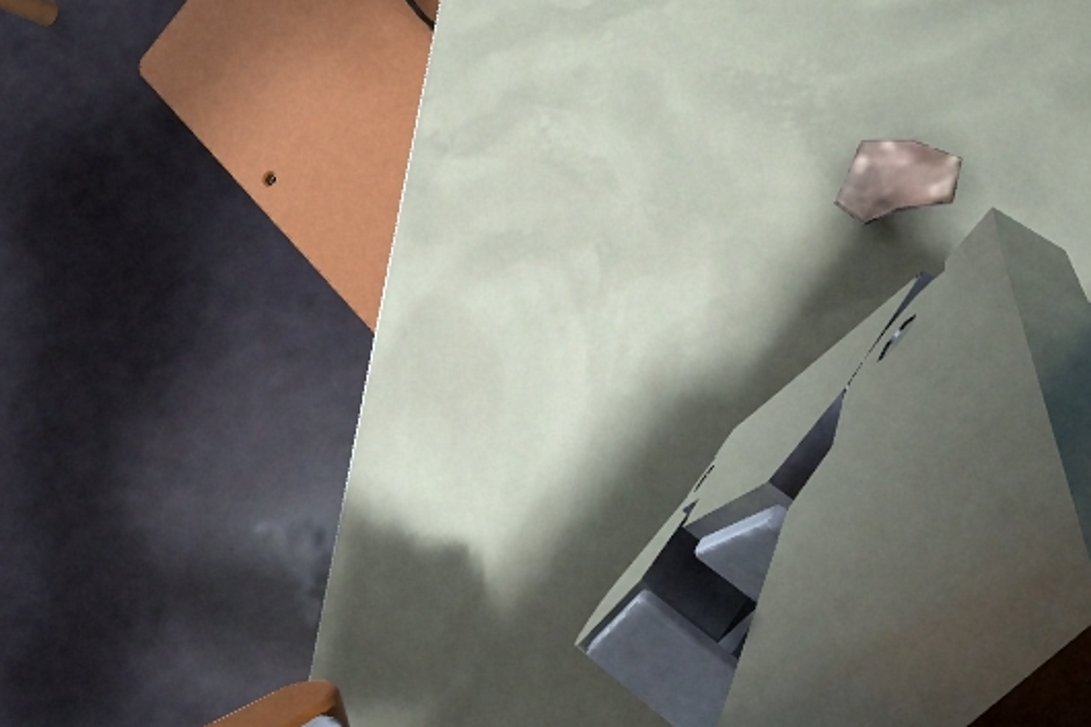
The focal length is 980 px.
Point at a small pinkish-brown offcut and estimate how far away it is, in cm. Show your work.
Location: (896, 186)
Edge pixels: (898, 140), (898, 211)
Size in pixels = 211 - 140 = 71 px
Physical size: about 1.4 cm
Distance = focal length * physical size / size in pixels = 980 * 1.4 / 71 = 19.3 cm
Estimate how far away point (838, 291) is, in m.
0.201
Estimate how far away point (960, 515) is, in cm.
4.3
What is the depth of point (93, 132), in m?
1.221
